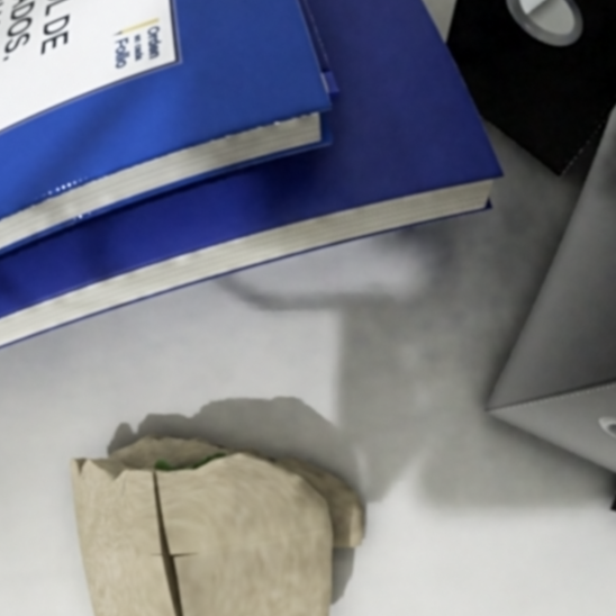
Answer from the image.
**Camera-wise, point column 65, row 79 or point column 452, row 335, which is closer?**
point column 65, row 79

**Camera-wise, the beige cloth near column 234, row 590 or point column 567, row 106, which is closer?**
the beige cloth near column 234, row 590

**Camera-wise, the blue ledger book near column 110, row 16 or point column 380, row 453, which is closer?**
the blue ledger book near column 110, row 16

